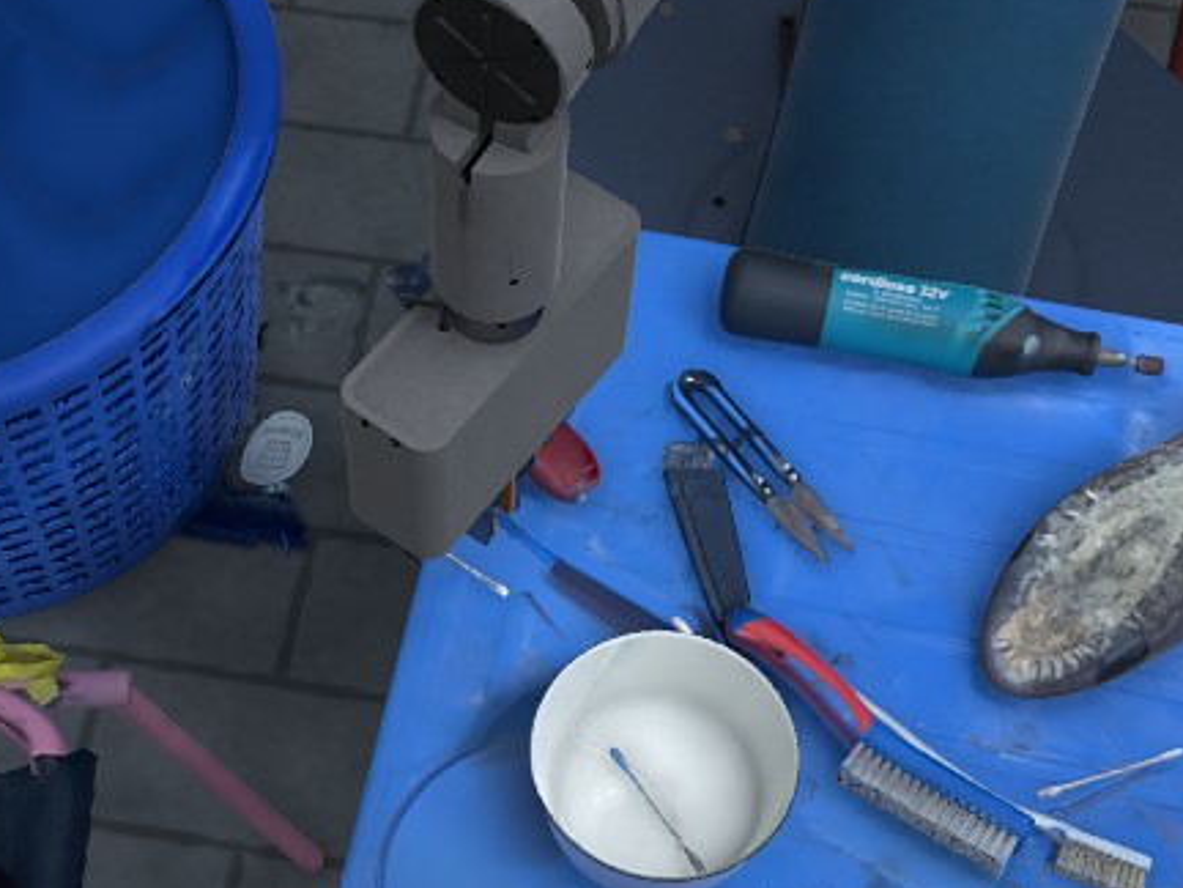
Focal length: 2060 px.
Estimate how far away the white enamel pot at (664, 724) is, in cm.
89.1
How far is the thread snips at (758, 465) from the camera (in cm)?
103.5
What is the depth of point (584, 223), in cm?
78.9
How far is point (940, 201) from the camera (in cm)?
114.3
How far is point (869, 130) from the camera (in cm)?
111.8
